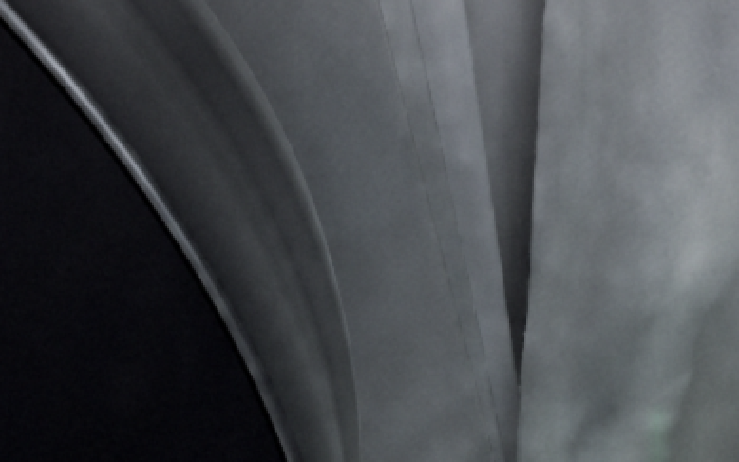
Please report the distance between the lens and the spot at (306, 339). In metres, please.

0.120

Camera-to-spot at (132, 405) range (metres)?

0.211

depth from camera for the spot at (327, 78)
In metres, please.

0.192

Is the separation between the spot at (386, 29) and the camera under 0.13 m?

no

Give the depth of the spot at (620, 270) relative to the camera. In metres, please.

0.203

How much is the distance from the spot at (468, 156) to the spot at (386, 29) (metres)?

0.030

